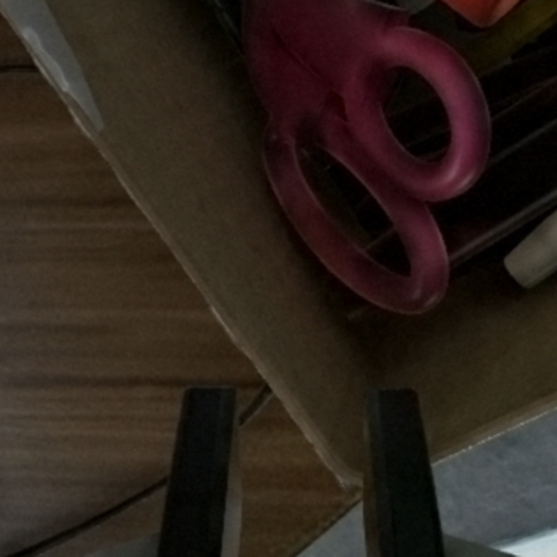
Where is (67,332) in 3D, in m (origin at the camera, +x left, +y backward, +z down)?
(0.058, -0.297, 0.015)

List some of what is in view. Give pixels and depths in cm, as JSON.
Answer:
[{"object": "pink scissors", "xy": [298, 46], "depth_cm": 20.1}]

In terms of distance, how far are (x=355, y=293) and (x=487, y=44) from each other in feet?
0.177

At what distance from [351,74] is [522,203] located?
0.038 metres

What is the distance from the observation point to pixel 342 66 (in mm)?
192

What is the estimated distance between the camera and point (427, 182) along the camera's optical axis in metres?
0.178

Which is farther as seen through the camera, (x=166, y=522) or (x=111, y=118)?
(x=111, y=118)

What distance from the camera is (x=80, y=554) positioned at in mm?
318

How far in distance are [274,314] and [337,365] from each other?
20 mm

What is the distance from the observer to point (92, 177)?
28.2cm

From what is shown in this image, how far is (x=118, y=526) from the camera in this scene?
0.313 meters

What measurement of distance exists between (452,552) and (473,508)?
75.2cm

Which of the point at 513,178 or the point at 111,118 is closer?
the point at 111,118

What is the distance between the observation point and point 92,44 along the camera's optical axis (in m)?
0.177

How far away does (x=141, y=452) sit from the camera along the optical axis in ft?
0.996

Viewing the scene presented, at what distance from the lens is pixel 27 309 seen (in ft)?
0.976

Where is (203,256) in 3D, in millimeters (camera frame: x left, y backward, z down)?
(12, -169, -3)
